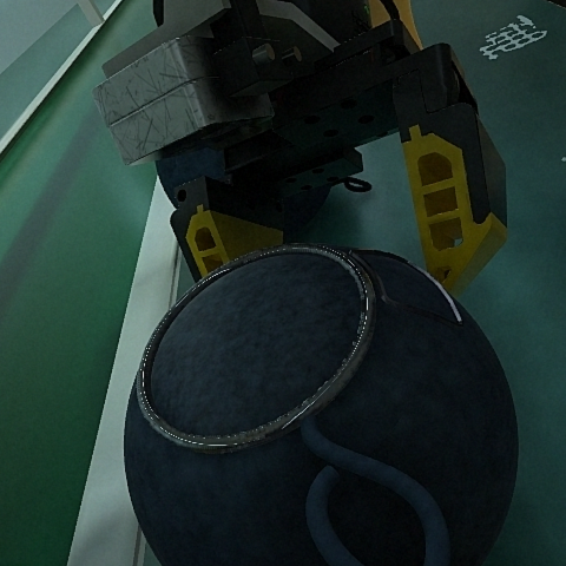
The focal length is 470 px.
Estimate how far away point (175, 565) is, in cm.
12.4
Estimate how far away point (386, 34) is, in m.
0.164
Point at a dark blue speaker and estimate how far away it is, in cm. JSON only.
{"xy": [289, 475], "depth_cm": 10.5}
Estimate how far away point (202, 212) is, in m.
0.214
